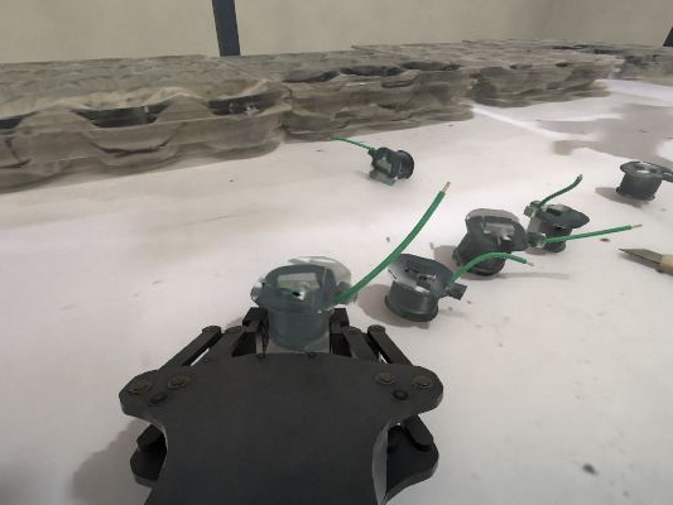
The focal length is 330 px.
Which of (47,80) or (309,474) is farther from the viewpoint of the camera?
(47,80)

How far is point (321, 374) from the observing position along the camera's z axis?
0.319 ft

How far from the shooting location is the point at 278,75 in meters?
0.524

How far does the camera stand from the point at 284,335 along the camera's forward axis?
0.486 ft

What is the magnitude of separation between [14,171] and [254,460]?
0.398 m

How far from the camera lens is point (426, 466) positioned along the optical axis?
92 mm

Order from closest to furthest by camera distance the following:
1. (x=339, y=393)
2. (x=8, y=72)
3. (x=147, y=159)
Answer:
(x=339, y=393) < (x=147, y=159) < (x=8, y=72)

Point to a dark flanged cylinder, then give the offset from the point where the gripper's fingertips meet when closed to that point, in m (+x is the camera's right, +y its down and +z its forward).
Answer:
(299, 292), offset (0.004, -0.017, -0.027)

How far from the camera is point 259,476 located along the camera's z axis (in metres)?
0.063

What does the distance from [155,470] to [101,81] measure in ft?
1.865

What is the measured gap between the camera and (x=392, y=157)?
32.4 centimetres

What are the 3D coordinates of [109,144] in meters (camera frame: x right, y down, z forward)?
(-0.237, -0.113, 0.330)

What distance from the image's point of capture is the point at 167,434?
0.240ft

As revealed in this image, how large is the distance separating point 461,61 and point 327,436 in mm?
870

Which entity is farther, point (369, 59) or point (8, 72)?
point (369, 59)

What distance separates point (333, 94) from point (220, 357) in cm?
45.8

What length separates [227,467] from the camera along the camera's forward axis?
0.213ft

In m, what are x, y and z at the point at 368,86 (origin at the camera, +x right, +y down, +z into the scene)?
(0.047, -0.253, 0.503)
